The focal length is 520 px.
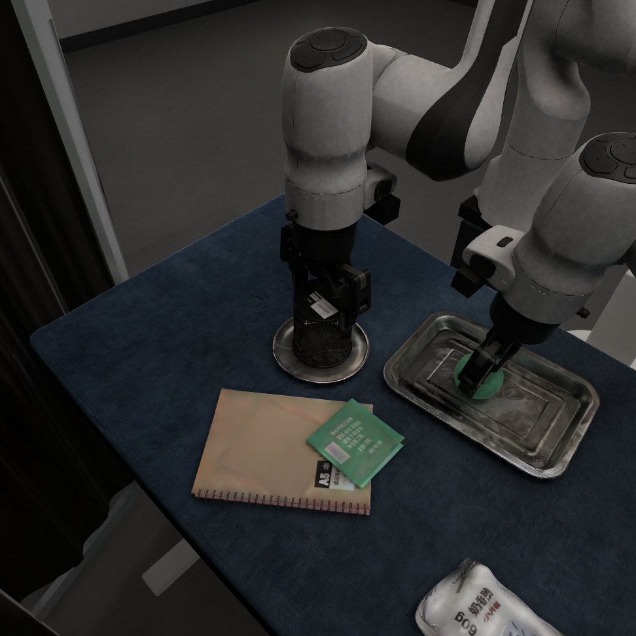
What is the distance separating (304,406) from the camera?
0.68 metres

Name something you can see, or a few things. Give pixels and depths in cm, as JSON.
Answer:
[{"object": "notebook", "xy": [268, 468], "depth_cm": 62.0}, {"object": "dish", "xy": [358, 353], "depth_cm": 75.6}, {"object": "green packet", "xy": [347, 449], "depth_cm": 63.0}, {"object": "mesh holder", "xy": [316, 298], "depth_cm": 70.0}]

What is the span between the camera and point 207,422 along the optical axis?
67.7cm

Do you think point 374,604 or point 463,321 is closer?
point 374,604

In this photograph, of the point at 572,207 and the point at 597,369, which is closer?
the point at 572,207

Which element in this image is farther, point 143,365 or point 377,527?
point 143,365

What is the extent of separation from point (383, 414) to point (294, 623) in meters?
0.27

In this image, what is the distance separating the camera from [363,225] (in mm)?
976

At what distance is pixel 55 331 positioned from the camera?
78.1 cm

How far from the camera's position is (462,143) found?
1.578 ft

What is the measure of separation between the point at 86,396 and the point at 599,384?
704 millimetres

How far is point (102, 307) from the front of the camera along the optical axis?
2.681ft

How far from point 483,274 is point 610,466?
304 mm

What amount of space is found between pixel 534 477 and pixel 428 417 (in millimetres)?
144

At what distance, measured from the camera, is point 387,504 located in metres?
0.60

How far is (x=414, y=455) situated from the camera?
0.65 meters

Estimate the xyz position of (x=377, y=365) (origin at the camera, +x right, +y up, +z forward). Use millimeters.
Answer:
(85, -68, 746)

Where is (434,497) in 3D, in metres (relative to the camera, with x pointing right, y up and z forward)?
(0.136, -0.210, 0.611)
